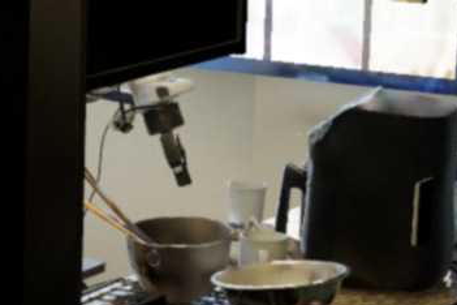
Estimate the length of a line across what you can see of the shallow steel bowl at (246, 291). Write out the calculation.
Real size ≈ 19.9 cm
Edge pixels: (222, 291), (338, 291)
Size in pixels = 338 - 222 = 116 px
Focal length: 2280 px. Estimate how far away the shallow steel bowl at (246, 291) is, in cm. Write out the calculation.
Distance from the camera = focal length × real size / size in pixels = 2280 × 19.9 / 116 = 391.1 cm
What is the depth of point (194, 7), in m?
3.197
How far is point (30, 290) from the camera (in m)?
2.963
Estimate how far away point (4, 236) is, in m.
2.848
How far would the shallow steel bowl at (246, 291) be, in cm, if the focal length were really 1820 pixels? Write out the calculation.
Distance from the camera = focal length × real size / size in pixels = 1820 × 19.9 / 116 = 312.2 cm
